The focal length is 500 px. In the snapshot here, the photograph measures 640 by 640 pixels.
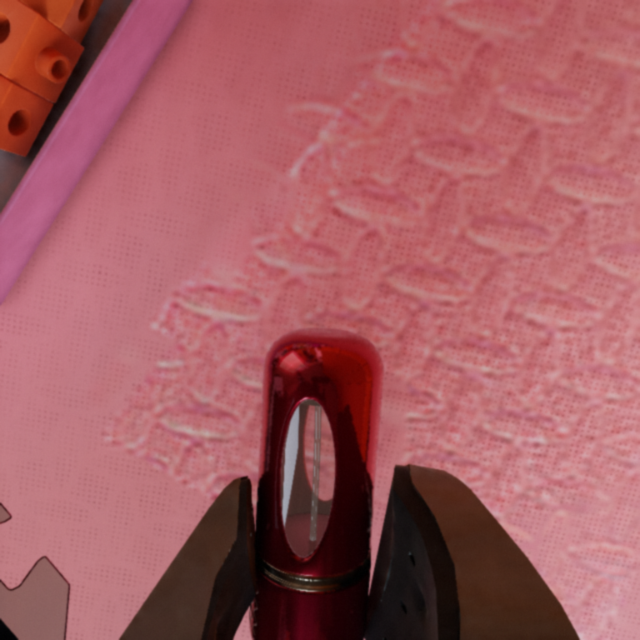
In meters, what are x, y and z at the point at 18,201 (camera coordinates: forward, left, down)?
(0.141, 0.085, -0.033)

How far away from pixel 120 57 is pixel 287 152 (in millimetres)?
55

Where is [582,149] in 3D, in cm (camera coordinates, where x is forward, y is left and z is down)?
(16.9, -8.8, -5.7)

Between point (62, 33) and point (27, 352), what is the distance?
105mm

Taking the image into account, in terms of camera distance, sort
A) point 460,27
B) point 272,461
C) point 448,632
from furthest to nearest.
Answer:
1. point 460,27
2. point 272,461
3. point 448,632

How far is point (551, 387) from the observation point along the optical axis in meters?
0.182

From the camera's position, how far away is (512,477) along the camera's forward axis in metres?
0.187

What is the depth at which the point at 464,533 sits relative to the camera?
72mm

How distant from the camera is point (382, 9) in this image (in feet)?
0.530

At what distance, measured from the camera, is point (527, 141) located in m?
0.169

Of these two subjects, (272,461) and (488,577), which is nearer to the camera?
(488,577)

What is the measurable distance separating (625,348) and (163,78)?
0.605 ft

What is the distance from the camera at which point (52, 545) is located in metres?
0.190

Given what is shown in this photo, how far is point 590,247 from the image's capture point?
17.4 cm

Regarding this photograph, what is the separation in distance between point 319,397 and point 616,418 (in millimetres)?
143

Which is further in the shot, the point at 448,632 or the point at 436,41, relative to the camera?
the point at 436,41

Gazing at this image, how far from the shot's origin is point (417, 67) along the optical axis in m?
0.164
